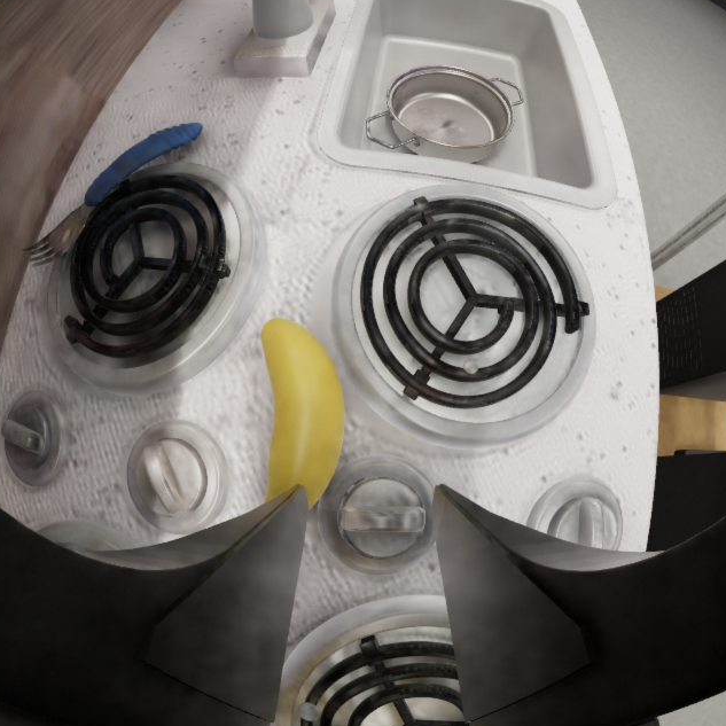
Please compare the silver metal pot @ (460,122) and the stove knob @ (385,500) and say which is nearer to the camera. The nearer one is the stove knob.
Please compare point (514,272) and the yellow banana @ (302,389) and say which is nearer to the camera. The nearer one is the yellow banana @ (302,389).
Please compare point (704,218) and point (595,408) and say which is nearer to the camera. The nearer one is point (595,408).
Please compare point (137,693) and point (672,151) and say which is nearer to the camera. The nearer one is point (137,693).
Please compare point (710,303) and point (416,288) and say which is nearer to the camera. The nearer one is point (416,288).
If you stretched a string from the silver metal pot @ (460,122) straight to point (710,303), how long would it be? Looks like 47.8 centimetres.
